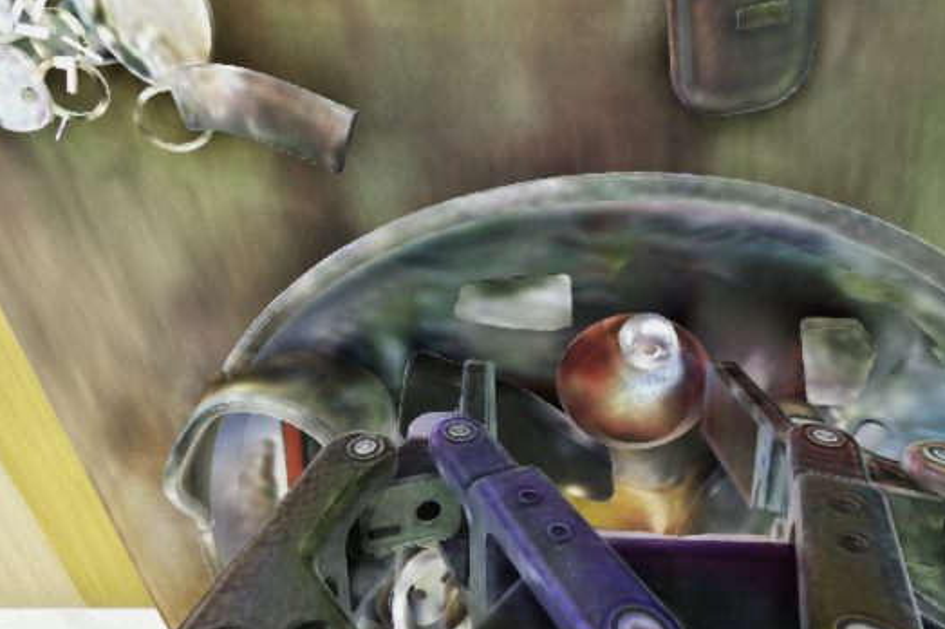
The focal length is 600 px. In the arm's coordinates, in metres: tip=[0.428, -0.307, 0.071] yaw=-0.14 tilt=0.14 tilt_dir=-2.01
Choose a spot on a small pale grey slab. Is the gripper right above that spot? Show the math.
Small pale grey slab: pixel (533, 308)
Where the gripper would land: (591, 378)
Gap right in the image ≈ -0.016 m
Gap up in the image ≈ 0.012 m
Image right, in the arm's axes = (cos(yaw), sin(yaw)) = (cos(-0.14), sin(-0.14)) = (0.990, -0.140)
Image up, in the arm's axes = (-sin(yaw), cos(yaw)) = (0.140, 0.990)
Move = gap right × image right + gap up × image up = -0.016 × (0.990, -0.140) + 0.012 × (0.140, 0.990) = (-0.014, 0.014) m
Goal = tip + move = (0.428, -0.307) + (-0.014, 0.014) = (0.414, -0.293) m
Distance to move = √((-0.014)² + 0.014²) = 0.01980 m
Lined up (within 0.02 m)? 0.01980 < 0.02, so yes
